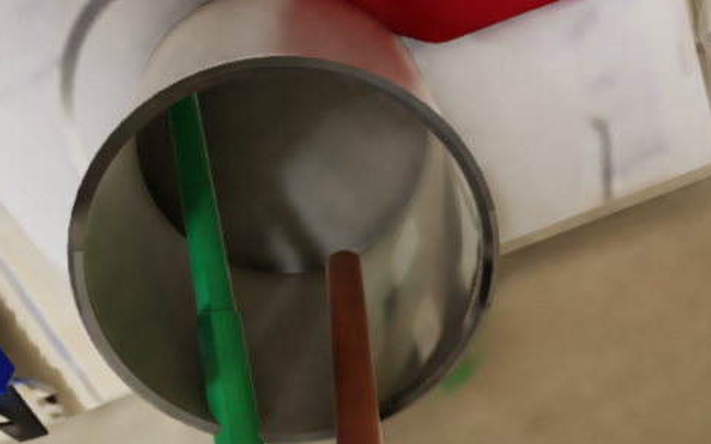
Camera distance of the green stick at (x=206, y=278)?
Answer:
I'd estimate 0.167 m.
What's nearer the camera in this picture, point (x=196, y=276) or point (x=67, y=359)?
Answer:
It looks like point (x=196, y=276) is nearer.
Is point (x=134, y=37) farther from the camera than point (x=544, y=241)?
Answer:
No
how far is point (x=196, y=276) from the green stick at (x=206, y=278) in real life
Answer:
Best guess: 0.003 m.
Is point (x=679, y=128) nearer to the point the photo was taken from than point (x=156, y=249)?
Answer:
No
Distance, point (x=156, y=249) to point (x=544, y=241)?
Answer:
Close to 0.140 m.
How far into the scene is point (x=126, y=247), counting from the camera?
Answer:
Depth: 0.178 m.
